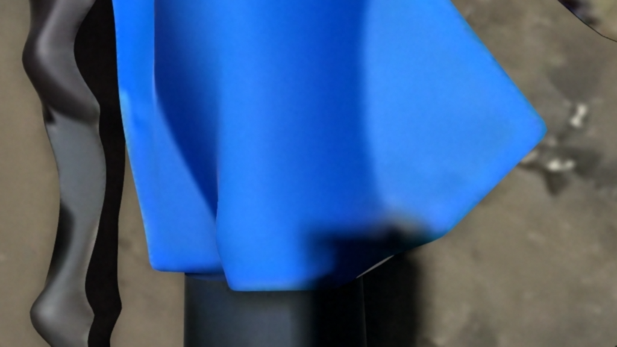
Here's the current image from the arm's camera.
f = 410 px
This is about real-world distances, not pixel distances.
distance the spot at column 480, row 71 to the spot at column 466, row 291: 7.1 centimetres
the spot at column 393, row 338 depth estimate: 11.9 centimetres
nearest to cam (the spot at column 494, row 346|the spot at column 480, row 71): The spot at column 480, row 71
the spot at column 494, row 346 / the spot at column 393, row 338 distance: 2.9 centimetres
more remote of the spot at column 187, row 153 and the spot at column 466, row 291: The spot at column 466, row 291
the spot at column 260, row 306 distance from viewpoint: 7.7 centimetres
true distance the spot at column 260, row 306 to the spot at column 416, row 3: 6.4 centimetres
